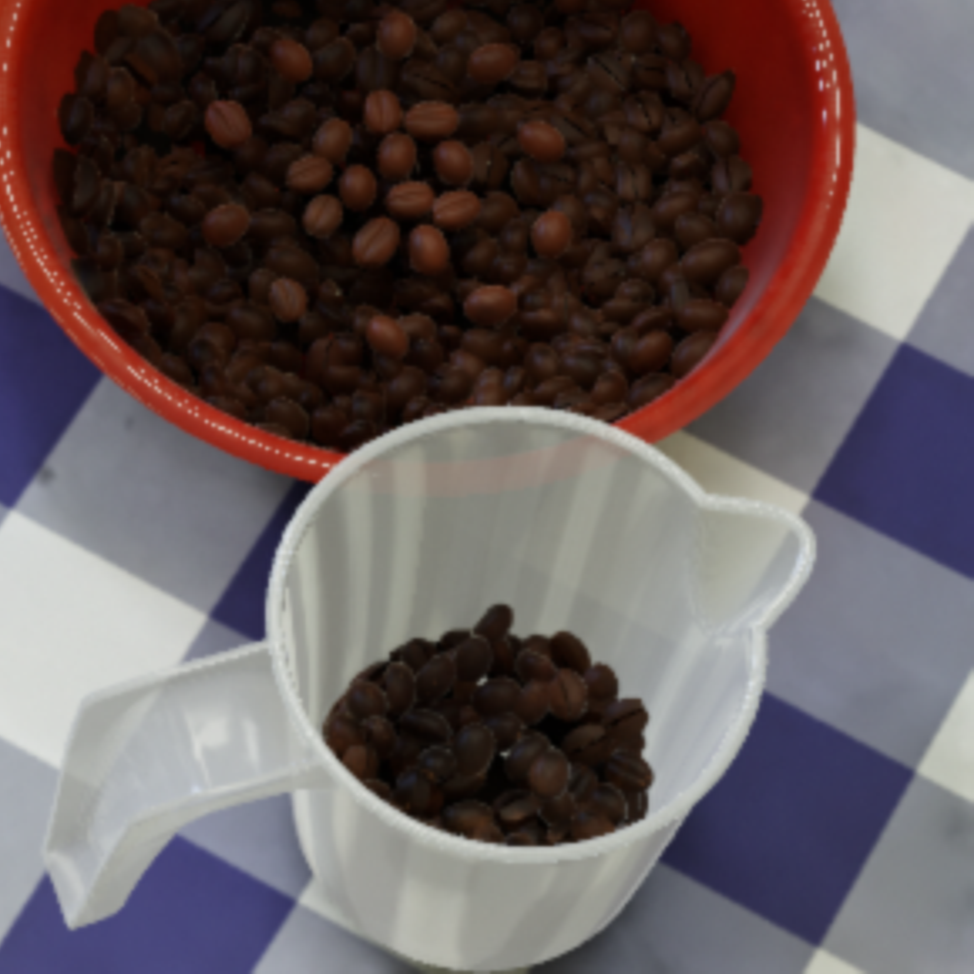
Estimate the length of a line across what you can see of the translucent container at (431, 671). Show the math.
True size ~ 10.1 cm
Edges: (401, 953), (459, 410)
Apparent size = sqrt((459 - 401)**2 + (953 - 410)**2) = 546 px
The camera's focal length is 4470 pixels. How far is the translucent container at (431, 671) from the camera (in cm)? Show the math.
Depth = focal length * true size / apparent size = 4470 * 10.1 / 546 = 82.7 cm
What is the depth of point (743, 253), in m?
0.855
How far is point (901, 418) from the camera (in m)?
0.867
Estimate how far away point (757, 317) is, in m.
0.813
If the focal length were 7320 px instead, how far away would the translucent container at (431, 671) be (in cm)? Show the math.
Depth = focal length * true size / apparent size = 7320 * 10.1 / 546 = 135.4 cm
